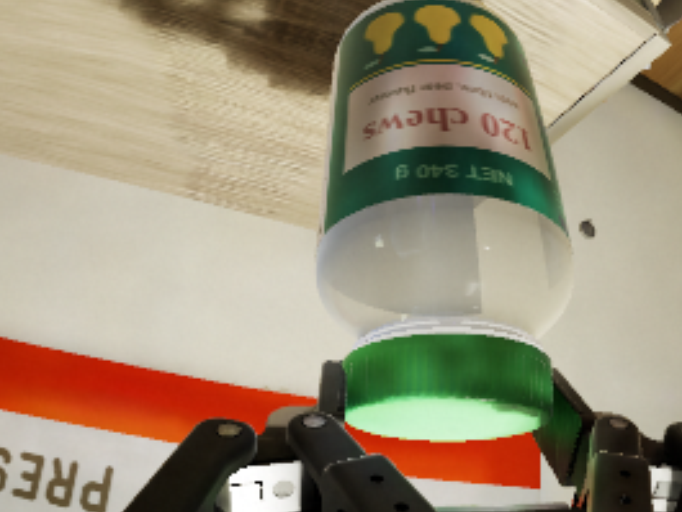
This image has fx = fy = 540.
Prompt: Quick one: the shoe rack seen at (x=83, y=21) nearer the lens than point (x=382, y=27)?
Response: No.

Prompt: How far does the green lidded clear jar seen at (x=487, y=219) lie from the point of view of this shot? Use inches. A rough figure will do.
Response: Roughly 5 inches.

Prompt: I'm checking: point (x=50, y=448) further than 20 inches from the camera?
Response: Yes.

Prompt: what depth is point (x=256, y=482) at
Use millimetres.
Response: Roughly 107 millimetres.

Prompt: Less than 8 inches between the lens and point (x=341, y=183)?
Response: Yes.

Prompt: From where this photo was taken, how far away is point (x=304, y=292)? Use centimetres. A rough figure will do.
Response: Roughly 98 centimetres.

